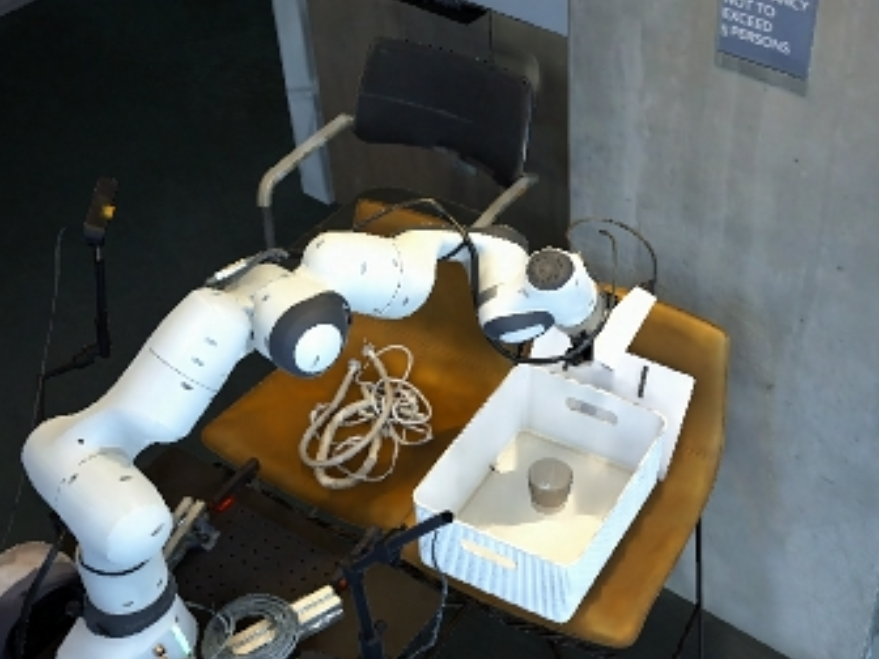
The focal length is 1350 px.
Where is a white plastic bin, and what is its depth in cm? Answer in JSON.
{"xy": [493, 503], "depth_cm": 232.9}
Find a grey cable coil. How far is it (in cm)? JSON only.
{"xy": [275, 608], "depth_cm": 199.2}
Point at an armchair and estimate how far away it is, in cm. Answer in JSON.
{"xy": [446, 103], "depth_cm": 327.2}
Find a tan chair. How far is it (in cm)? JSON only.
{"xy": [681, 341], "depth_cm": 230.6}
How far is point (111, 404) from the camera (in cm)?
170.4
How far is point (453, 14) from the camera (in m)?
3.312
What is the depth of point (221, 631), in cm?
195.9
